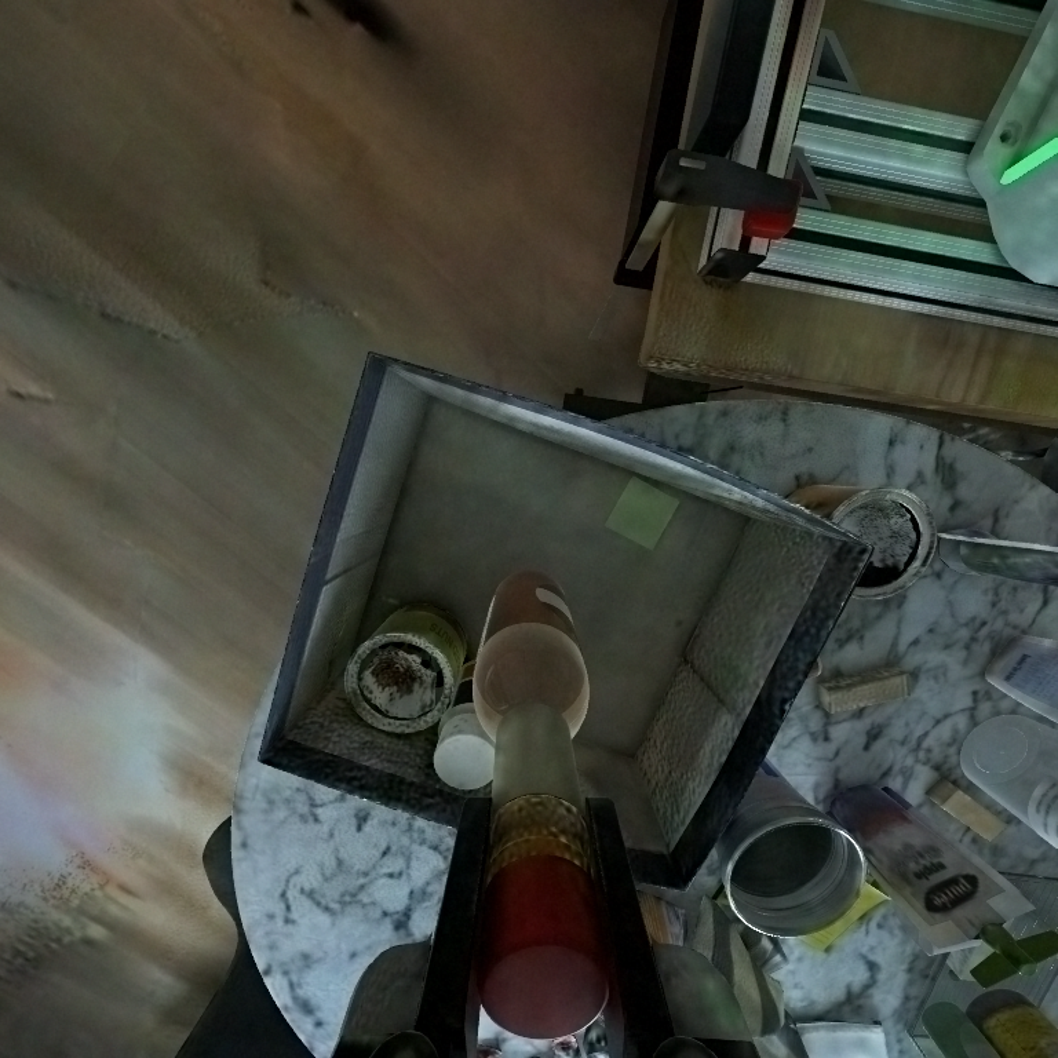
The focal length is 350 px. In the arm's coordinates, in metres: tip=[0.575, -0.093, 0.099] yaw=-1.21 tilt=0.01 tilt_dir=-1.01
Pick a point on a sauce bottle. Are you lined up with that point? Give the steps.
Sauce bottle: at (533, 657)
Where the gripper would land: (532, 672)
Offset right in the picture ≈ -0.001 m
Offset up in the picture ≈ 0.021 m
Picture right, in the arm's axes = (cos(yaw), sin(yaw)) = (cos(-1.21), sin(-1.21)) = (0.353, -0.936)
Picture up, in the arm's axes = (-sin(yaw), cos(yaw)) = (0.936, 0.353)
Move = offset right × picture right + offset up × picture up = -0.001 × (0.353, -0.936) + 0.021 × (0.936, 0.353) = (0.019, 0.008) m
New position = tip + move = (0.575, -0.093) + (0.019, 0.008) = (0.594, -0.085) m
Length of the move = √(0.019² + 0.008²) = 0.021 m
Lined up (within 0.02 m)? 0.021 ≥ 0.02, so no
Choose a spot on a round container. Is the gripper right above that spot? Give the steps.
Round container: at (807, 861)
Where the gripper would land: (532, 672)
Offset right in the picture ≈ 0.213 m
Offset up in the picture ≈ -0.208 m
Picture right, in the arm's axes = (cos(yaw), sin(yaw)) = (cos(-1.21), sin(-1.21)) = (0.353, -0.936)
Picture up, in the arm's axes = (-sin(yaw), cos(yaw)) = (0.936, 0.353)
Move = offset right × picture right + offset up × picture up = 0.213 × (0.353, -0.936) + (-0.208) × (0.936, 0.353) = (-0.119, -0.273) m
New position = tip + move = (0.575, -0.093) + (-0.119, -0.273) = (0.456, -0.366) m
Length of the move = √((-0.119)² + (-0.273)²) = 0.298 m
Lined up (within 0.02 m)? 0.298 ≥ 0.02, so no
